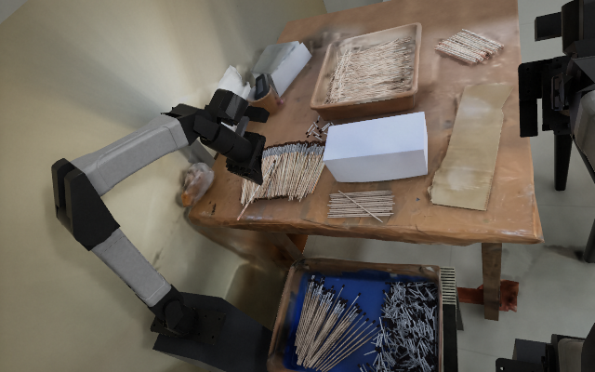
1. Given 600 mm, is the blue tray at (297, 283) nearer the camera than that?
no
2. What's the z-distance of the stick tray at (357, 85) from the camera?
roughly 1083 mm
3. Along the viewing direction, how far away is the white box at (359, 160)?
roughly 833 mm
4. Which would the camera see as farther away: the tan cardboard strip at (469, 179) or the spot at pixel (309, 145)?
the spot at pixel (309, 145)
5. Which is farther out, the spot at pixel (425, 357) or the spot at pixel (277, 177)?
the spot at pixel (277, 177)
